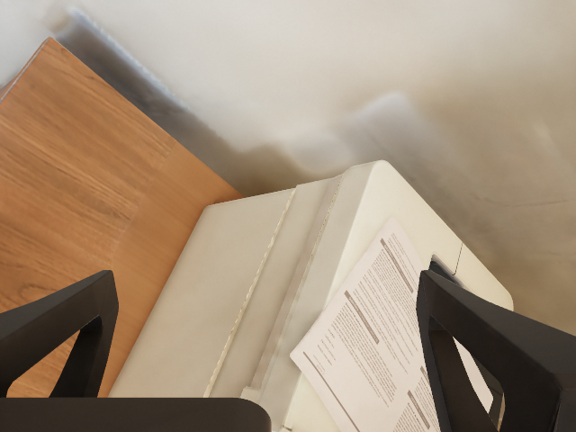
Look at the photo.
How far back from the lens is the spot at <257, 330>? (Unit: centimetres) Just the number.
58.2
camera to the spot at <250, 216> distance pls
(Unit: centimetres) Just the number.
72.0
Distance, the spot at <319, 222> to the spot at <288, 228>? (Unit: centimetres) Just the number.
6.0
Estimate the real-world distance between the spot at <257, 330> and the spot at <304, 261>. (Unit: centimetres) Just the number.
8.7
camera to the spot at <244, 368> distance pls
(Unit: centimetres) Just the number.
56.2
